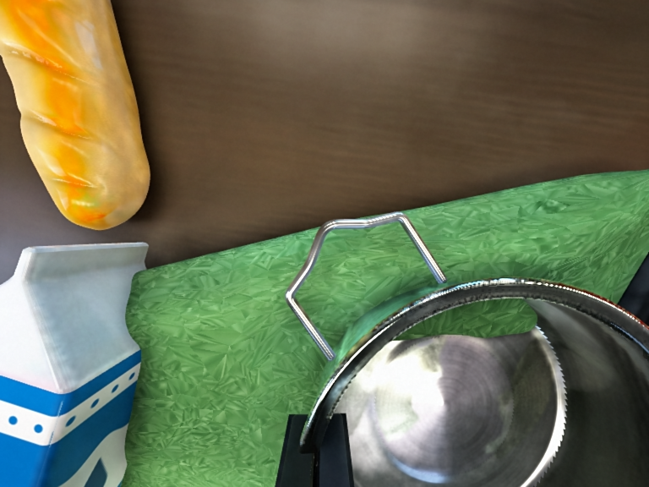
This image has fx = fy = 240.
The side offset from the fingertips to the toy bread loaf works out to 8.0 cm to the left.
For the fingers to point right at the toy bread loaf, the wrist-cam view says move up.
Only counting the approach direction, the toy bread loaf is forward of the fingertip plane by 1.1 cm.
